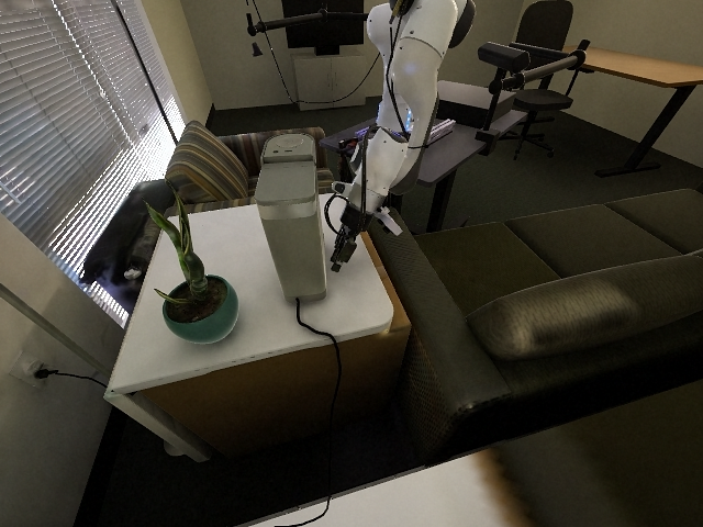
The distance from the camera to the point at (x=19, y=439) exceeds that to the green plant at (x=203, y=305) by 6in.
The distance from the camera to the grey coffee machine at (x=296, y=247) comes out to 22in.
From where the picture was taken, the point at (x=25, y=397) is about 31in away.
